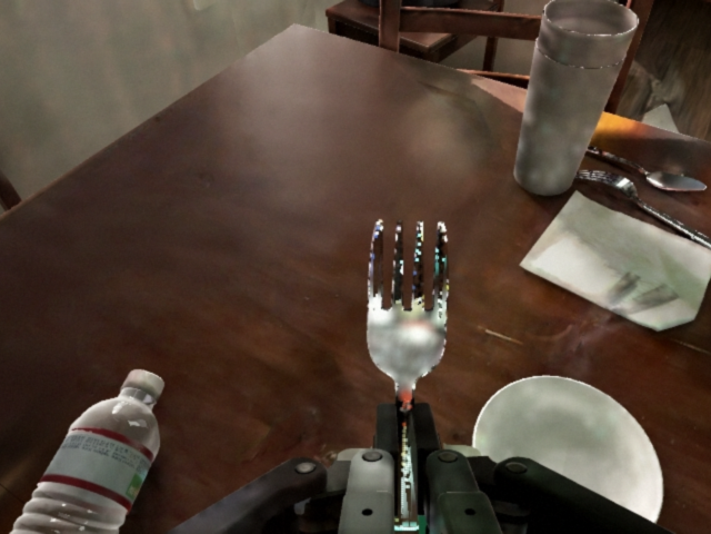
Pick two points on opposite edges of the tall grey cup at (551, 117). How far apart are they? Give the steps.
Physical span: about 7.9 cm
Edge pixels: (523, 112), (596, 127)
Apparent span = sqrt((596 - 523)^2 + (127 - 112)^2) = 75 px
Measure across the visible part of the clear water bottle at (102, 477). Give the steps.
Physical span: about 6.2 cm
Edge pixels: (57, 451), (135, 497)
Apparent span = sqrt((135 - 57)^2 + (497 - 451)^2) = 91 px
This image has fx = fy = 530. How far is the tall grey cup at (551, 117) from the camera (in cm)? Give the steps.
Depth = focal length * physical span / apparent span = 530 * 7.9 / 75 = 55.8 cm
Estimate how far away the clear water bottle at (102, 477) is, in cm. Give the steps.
Depth = focal length * physical span / apparent span = 530 * 6.2 / 91 = 36.1 cm
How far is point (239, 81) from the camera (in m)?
0.813
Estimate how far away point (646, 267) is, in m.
0.555
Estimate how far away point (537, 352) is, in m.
0.491
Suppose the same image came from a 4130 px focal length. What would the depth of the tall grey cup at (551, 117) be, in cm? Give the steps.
Depth = focal length * physical span / apparent span = 4130 * 7.9 / 75 = 435.0 cm
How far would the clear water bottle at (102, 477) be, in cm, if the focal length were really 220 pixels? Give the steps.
Depth = focal length * physical span / apparent span = 220 * 6.2 / 91 = 15.0 cm
